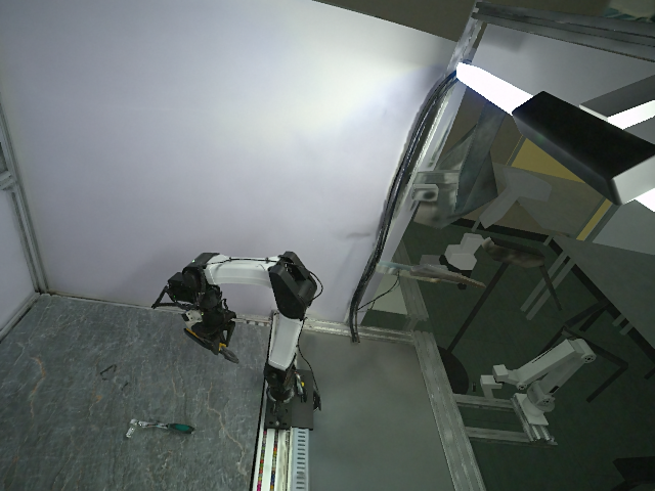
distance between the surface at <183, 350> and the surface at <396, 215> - 0.739 meters
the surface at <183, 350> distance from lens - 1.091 meters
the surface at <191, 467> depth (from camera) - 0.850 meters
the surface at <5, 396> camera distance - 0.880 meters
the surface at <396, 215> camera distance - 1.064 meters
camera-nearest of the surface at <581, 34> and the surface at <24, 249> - The surface at <581, 34>
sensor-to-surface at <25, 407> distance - 0.871 meters
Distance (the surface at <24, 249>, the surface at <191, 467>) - 0.789 meters
